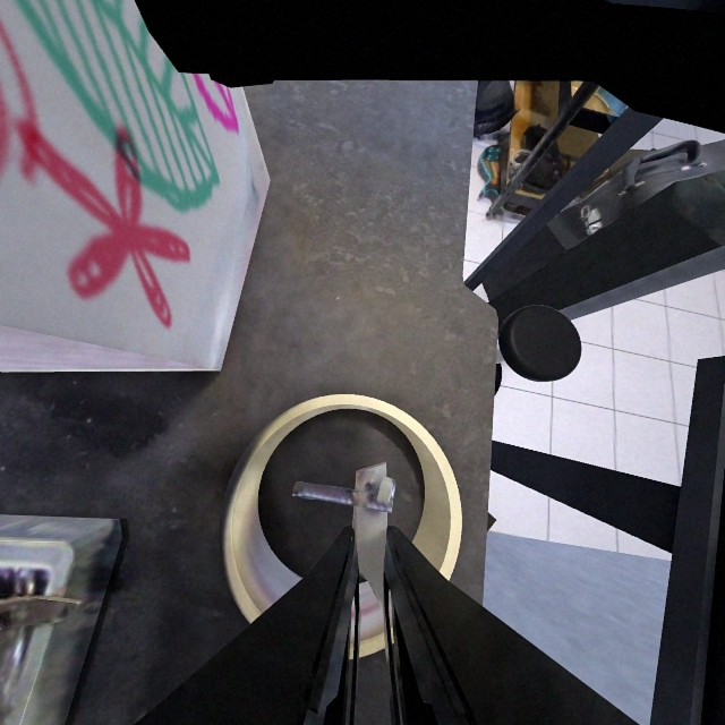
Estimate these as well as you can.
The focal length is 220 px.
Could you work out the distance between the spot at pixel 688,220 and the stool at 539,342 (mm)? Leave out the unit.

299

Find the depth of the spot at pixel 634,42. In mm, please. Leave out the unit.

13

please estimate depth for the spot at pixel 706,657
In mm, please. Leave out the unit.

106

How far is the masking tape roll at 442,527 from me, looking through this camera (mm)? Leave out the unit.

95

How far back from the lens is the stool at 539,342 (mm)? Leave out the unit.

563

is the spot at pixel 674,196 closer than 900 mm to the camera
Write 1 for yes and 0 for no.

1

